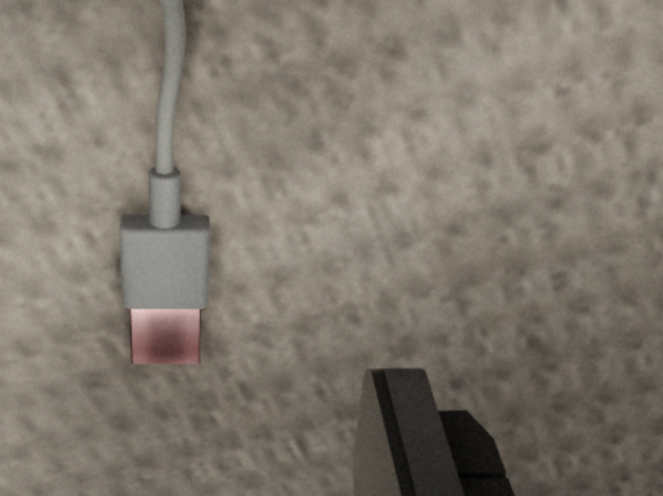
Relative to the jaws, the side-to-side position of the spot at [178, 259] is 0.001 m right.
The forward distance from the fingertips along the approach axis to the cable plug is 0.042 m.
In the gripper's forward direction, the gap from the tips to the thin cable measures 0.039 m.
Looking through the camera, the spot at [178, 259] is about 0.163 m away.
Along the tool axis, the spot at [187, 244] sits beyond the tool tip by 0.042 m.
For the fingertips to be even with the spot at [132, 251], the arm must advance 0.042 m.
